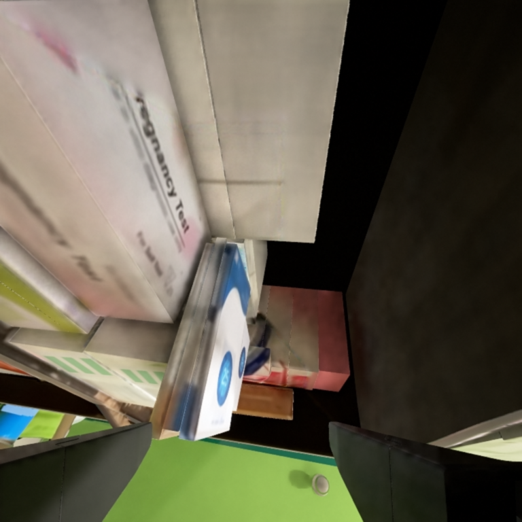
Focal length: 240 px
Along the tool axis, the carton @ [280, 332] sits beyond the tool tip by 26.8 centimetres.
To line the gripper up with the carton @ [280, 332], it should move 4.0 centimetres to the right and 0.1 centimetres up.
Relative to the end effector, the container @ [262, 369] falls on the right.
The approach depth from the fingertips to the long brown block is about 27.1 centimetres.
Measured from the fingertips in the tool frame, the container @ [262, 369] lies 1.2 centimetres to the right, 3.9 centimetres down and 21.6 centimetres forward.
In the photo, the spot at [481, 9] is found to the right of the gripper.
